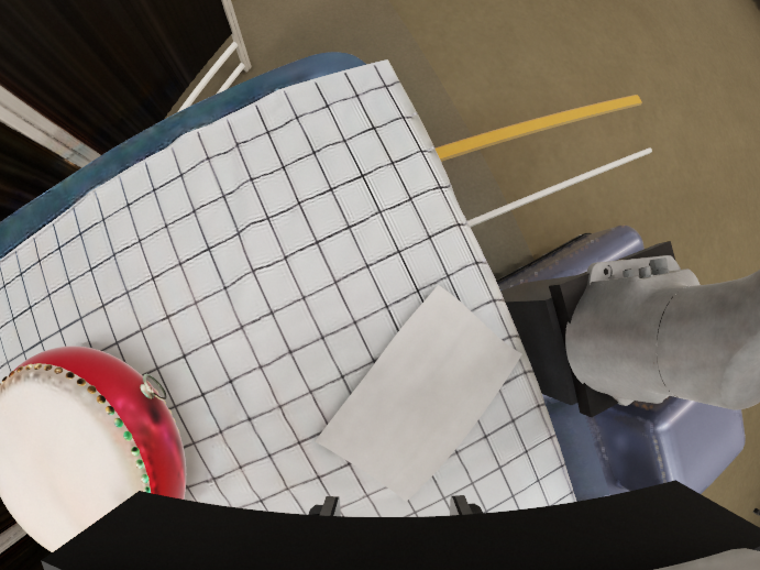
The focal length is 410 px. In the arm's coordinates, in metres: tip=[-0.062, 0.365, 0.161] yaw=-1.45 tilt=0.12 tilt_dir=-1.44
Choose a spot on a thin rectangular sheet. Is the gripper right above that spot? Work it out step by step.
Thin rectangular sheet: pixel (399, 444)
Where the gripper would land: (363, 407)
Gap right in the picture ~ 0.041 m
Gap up in the picture ~ -0.045 m
Picture right, in the arm's axes = (cos(yaw), sin(yaw)) = (cos(-1.45), sin(-1.45)) = (0.121, -0.993)
Picture up, in the arm's axes = (-sin(yaw), cos(yaw)) = (0.993, 0.121)
Move = gap right * picture right + gap up * picture up = 0.041 * (0.121, -0.993) + (-0.045) * (0.993, 0.121) = (-0.040, -0.046) m
New position = tip + move = (-0.062, 0.365) + (-0.040, -0.046) = (-0.102, 0.319) m
Distance to move = sqrt((-0.040)**2 + (-0.046)**2) = 0.061 m
Lined up (within 0.02 m)? 0.061 >= 0.02, so no
